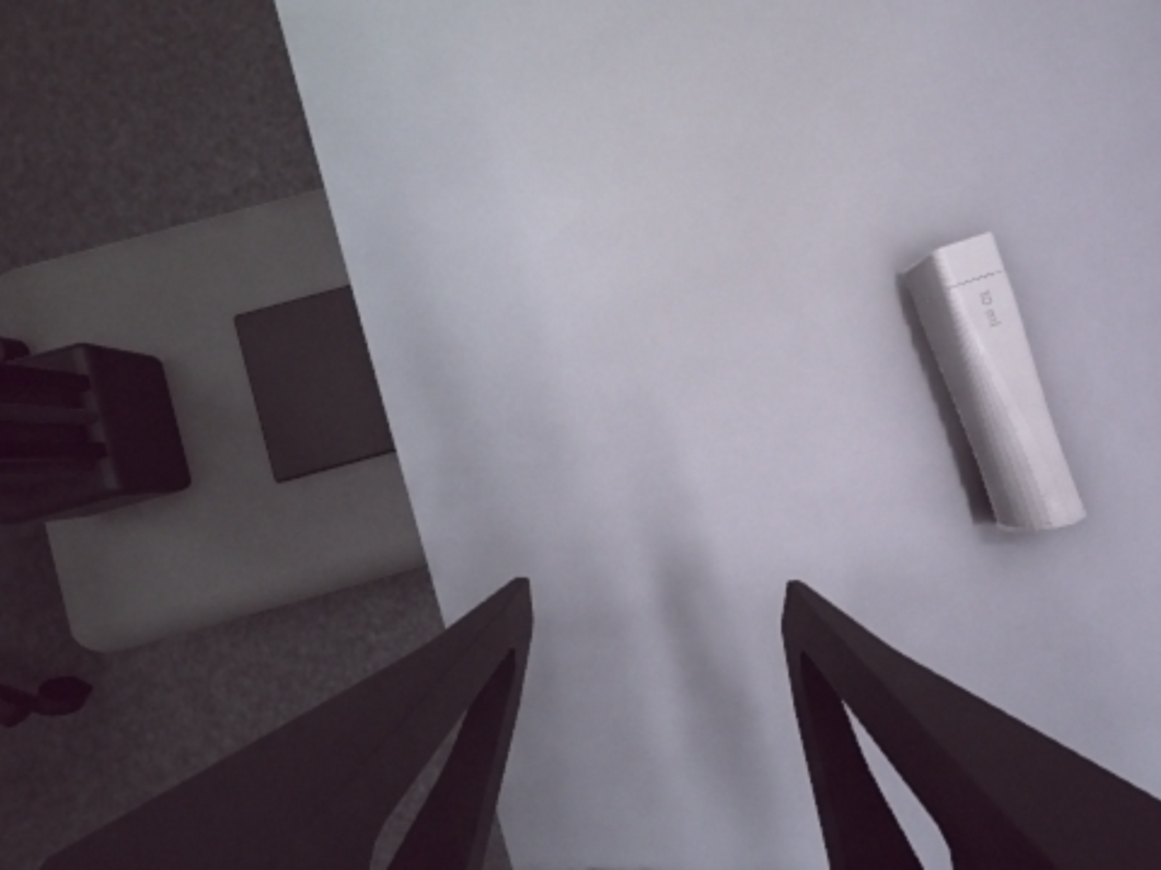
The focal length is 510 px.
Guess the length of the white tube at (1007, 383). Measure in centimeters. 6.1
